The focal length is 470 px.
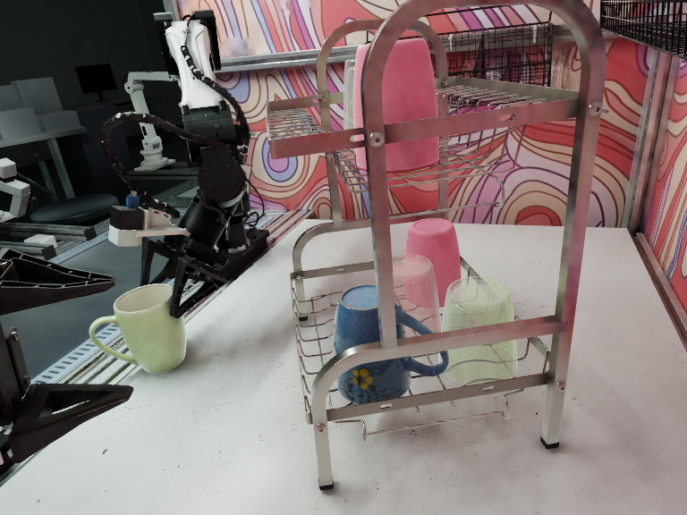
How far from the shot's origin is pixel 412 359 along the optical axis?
0.476 meters

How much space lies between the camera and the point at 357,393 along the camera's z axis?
46.2 cm

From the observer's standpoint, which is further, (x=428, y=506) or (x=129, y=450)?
(x=129, y=450)

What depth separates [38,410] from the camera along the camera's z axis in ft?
1.123

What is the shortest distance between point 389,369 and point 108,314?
1.914 feet

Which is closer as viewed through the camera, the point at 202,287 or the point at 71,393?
the point at 71,393

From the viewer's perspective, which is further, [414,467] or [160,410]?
[160,410]

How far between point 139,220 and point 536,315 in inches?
21.92

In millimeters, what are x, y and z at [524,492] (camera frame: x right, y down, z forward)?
(164, 213, 423)

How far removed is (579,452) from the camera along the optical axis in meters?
0.456

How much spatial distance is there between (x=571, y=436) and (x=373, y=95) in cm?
39.6

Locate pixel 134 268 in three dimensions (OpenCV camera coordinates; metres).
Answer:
(-0.442, 0.024, 0.988)

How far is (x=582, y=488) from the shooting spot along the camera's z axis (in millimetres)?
421

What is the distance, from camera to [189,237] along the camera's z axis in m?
0.628

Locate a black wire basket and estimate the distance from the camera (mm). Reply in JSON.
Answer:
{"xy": [482, 56], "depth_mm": 857}

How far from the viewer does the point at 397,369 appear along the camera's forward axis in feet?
1.496

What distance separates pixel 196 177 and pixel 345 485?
1.404 metres

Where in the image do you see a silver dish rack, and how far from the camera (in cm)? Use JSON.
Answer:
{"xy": [588, 105], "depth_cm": 32.8}

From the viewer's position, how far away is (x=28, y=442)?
0.323 meters
